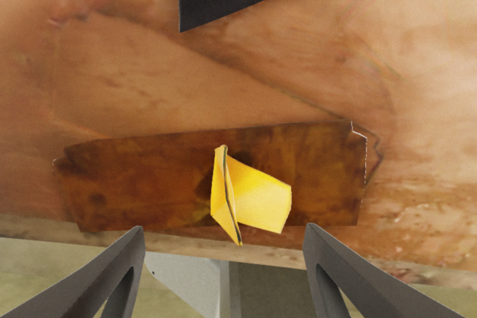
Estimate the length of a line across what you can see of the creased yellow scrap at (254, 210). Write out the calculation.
True size ≈ 4.5 cm
Opposite edges: (211, 183), (282, 227)
Apparent size = √((282 - 211)² + (227 - 183)²) = 84 px
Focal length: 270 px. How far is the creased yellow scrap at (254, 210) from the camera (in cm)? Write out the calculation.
Depth = focal length · true size / apparent size = 270 · 4.5 / 84 = 14.5 cm
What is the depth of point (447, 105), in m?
0.131
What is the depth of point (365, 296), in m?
0.065
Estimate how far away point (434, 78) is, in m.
0.126
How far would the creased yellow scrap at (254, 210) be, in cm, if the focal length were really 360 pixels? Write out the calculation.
Depth = focal length · true size / apparent size = 360 · 4.5 / 84 = 19.3 cm
